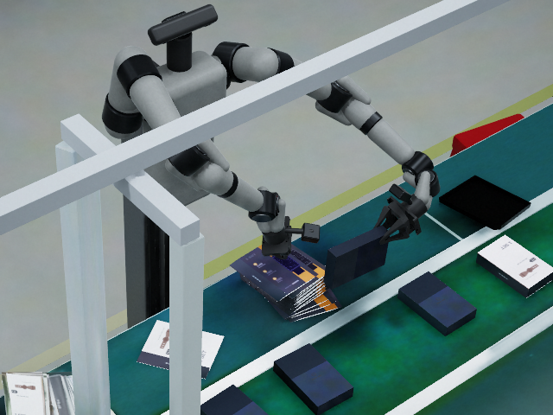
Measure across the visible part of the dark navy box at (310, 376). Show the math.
Actual size ~ 17.6 cm
Edge pixels: (287, 354), (338, 404)
Size in the image = sqrt((338 - 287)**2 + (404 - 354)**2) = 71 px
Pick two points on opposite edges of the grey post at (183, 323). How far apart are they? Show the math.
Actual size ~ 5.8 cm
Edge pixels: (169, 323), (201, 323)
Size in the image = 201 - 169 = 32 px
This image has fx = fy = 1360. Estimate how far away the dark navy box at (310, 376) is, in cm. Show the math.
Depth = focal length * actual size / size in the image = 1360 * 17.6 / 71 = 337.1 cm
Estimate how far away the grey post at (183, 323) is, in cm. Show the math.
Depth = focal length * actual size / size in the image = 1360 * 5.8 / 32 = 246.5 cm
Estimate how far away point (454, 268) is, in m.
3.555
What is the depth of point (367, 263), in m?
3.351
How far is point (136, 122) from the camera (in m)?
3.171
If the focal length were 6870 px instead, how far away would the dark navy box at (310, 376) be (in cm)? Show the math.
Depth = focal length * actual size / size in the image = 6870 * 17.6 / 71 = 1703.0 cm
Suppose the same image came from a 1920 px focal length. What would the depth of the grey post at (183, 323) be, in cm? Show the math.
Depth = focal length * actual size / size in the image = 1920 * 5.8 / 32 = 348.0 cm
